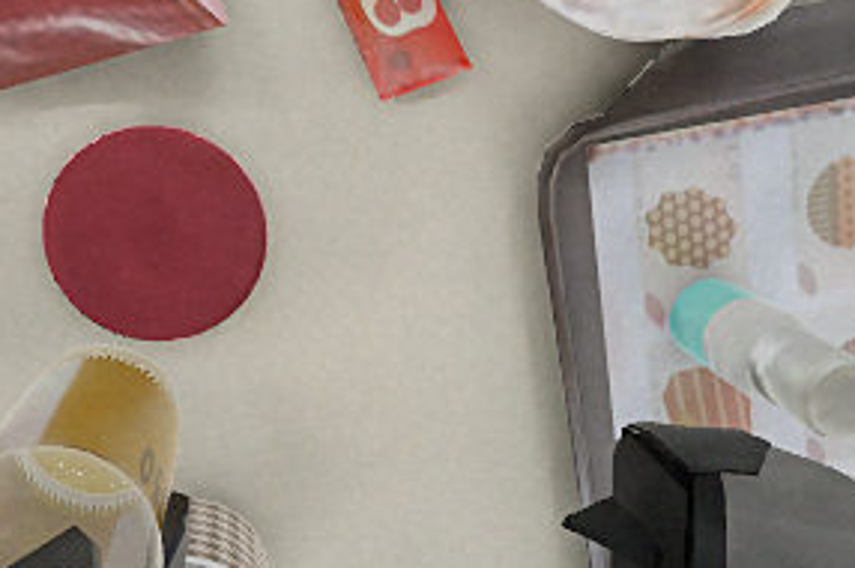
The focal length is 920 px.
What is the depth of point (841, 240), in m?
0.422
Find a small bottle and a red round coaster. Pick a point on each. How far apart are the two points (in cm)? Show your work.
Small bottle: at (739, 357), depth ≈ 36.1 cm
Red round coaster: at (162, 264), depth ≈ 38.5 cm
Offset across the image ≈ 23.5 cm
Depth offset = 38.5 - 36.1 = 2.4 cm
Straight-line distance = √(offset across the image² + depth offset²) = √(23.5² + 2.4²) = 23.6 cm
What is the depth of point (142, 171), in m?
0.374
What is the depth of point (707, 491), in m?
0.080
